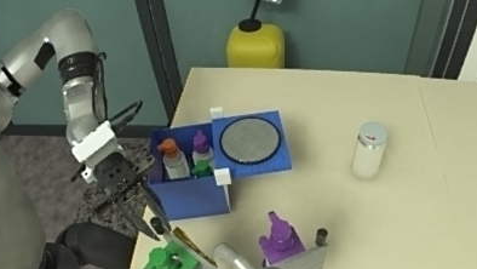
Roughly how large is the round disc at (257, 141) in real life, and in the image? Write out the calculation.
Physical size ~ 10.3 cm
Edges: (219, 141), (280, 141)
Size in pixels = 280 - 219 = 61 px
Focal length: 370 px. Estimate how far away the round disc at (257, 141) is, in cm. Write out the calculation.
Distance = focal length * physical size / size in pixels = 370 * 10.3 / 61 = 62.5 cm
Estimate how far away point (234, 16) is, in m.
1.33
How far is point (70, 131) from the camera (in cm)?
44.1
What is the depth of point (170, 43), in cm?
139.5
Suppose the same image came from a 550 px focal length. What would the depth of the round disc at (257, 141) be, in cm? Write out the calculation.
Distance = focal length * physical size / size in pixels = 550 * 10.3 / 61 = 92.9 cm
